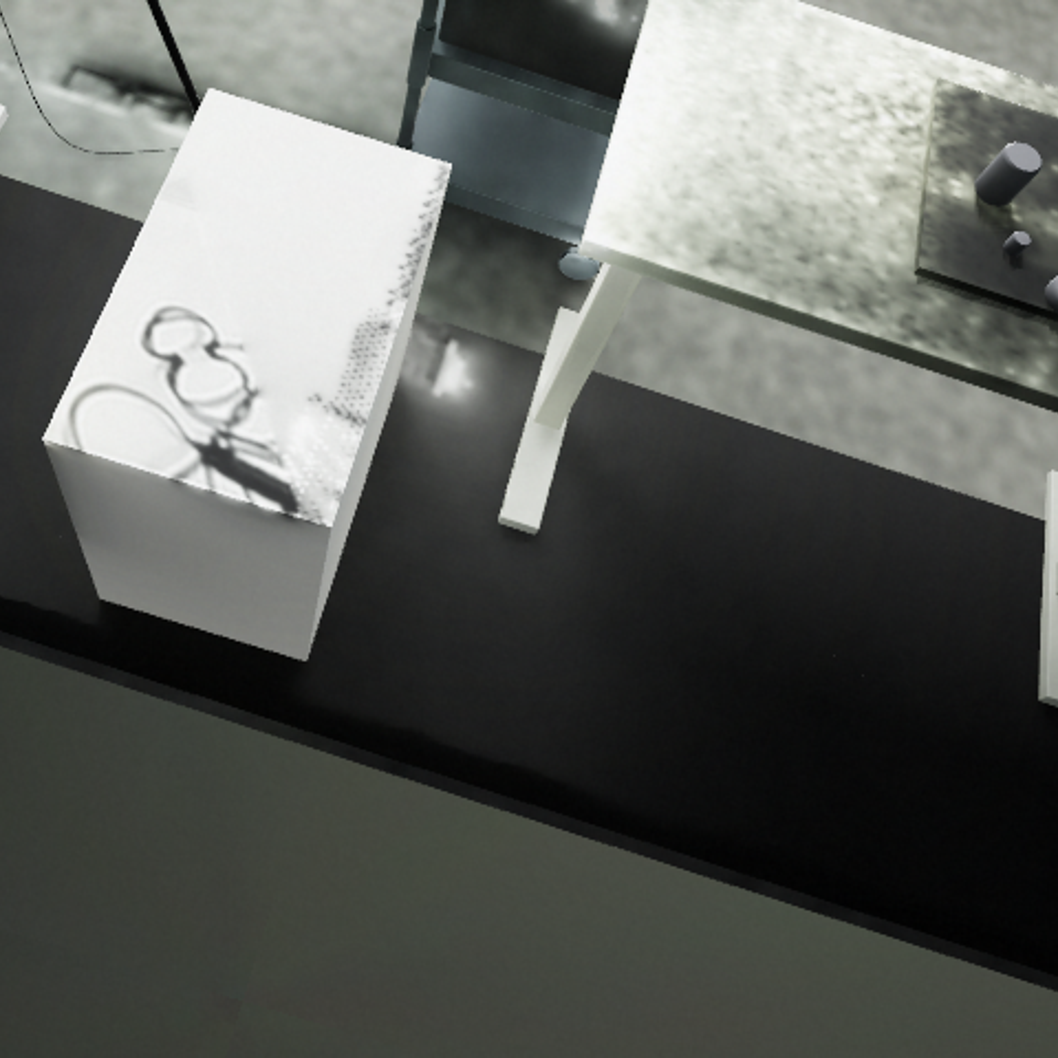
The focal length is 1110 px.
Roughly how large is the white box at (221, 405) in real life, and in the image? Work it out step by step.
Physical size ≈ 76.3 cm
Edges: (154, 614), (314, 121)
Size in pixels = √((314 - 154)² + (614 - 121)²) = 518 px
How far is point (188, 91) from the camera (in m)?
1.973
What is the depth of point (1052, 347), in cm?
128.4
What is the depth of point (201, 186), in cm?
144.5
